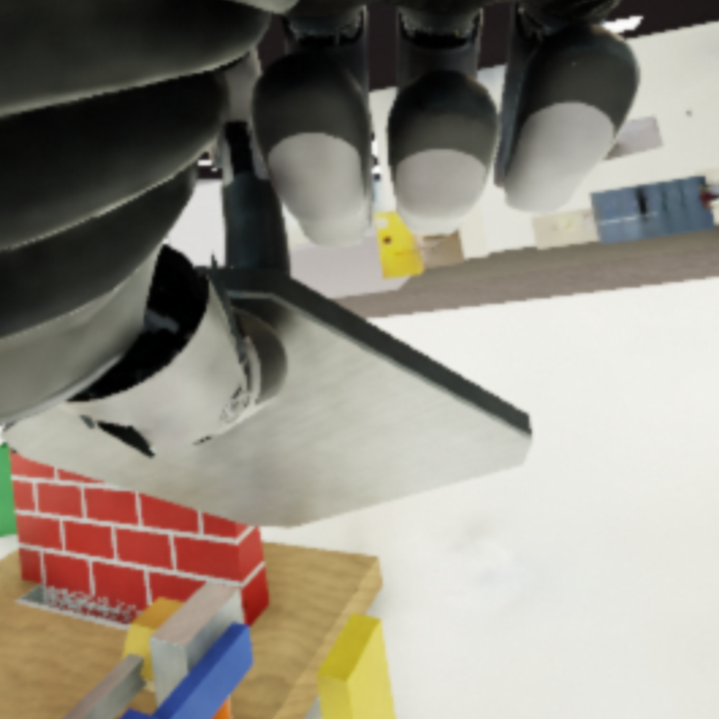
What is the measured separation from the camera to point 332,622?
26.4 centimetres

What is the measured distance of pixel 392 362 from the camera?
4.09 inches

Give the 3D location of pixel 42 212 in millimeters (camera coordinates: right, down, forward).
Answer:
(-16, -8, 27)

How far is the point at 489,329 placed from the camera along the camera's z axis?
0.687m

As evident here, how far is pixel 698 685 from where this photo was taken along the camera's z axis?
8.65 inches

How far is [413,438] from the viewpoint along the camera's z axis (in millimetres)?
133

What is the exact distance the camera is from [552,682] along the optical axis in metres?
0.235

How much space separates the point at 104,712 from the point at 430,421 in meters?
0.144

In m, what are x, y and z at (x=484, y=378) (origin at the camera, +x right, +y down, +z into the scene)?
(0.124, -0.001, 0.528)

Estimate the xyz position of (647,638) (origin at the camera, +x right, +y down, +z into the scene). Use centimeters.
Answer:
(11.1, 9.0, 24.0)

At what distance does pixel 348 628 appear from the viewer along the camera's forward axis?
8.34 inches

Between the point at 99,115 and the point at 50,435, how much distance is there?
138 mm

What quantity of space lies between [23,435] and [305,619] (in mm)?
154

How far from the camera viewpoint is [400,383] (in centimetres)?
11.0

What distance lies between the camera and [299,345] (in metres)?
0.101
